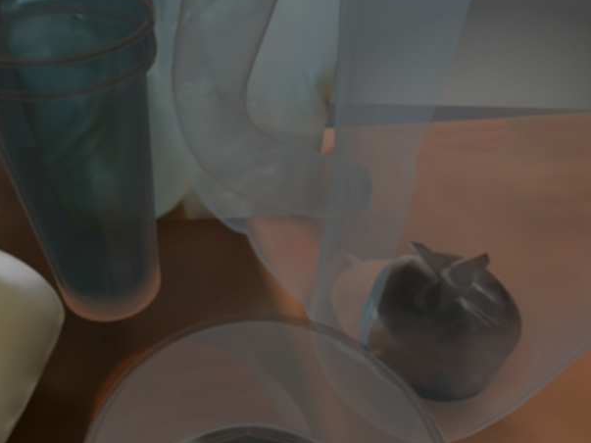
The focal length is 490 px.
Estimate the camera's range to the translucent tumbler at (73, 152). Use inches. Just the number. 6.5
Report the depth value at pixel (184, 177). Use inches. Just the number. 10.8
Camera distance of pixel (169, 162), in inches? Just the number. 10.5
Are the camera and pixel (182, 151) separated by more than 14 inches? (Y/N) N
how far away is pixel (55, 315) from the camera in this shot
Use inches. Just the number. 7.4
